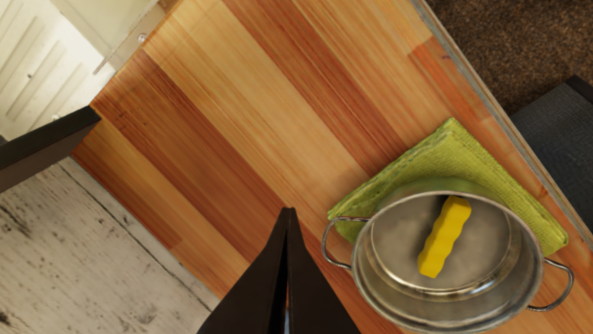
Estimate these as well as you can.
### Work out how far the spot at (x=477, y=118) is from the camera's viewpoint. (in m) Number only.
0.212

### Please identify which of the spot at (x=563, y=179) and the silver metal pot at (x=505, y=265) is nearest the camera.
silver metal pot at (x=505, y=265)

### How far into the scene is the spot at (x=153, y=190), counting from the camera? (in m) Number only.
0.290

